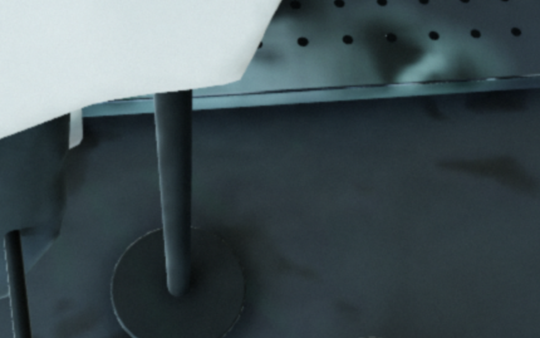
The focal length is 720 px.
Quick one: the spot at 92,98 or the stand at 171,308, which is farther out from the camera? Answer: Probably the stand at 171,308.
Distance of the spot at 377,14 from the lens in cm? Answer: 40.6 cm, roughly.
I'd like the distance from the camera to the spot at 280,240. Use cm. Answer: Close to 35.7 cm.
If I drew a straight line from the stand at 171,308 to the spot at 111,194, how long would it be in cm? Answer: Around 7.4 cm, point to point.
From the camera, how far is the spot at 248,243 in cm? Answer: Roughly 35.5 cm.
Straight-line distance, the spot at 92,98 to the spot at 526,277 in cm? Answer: roughly 27.5 cm
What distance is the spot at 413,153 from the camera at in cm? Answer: That's 38.8 cm.
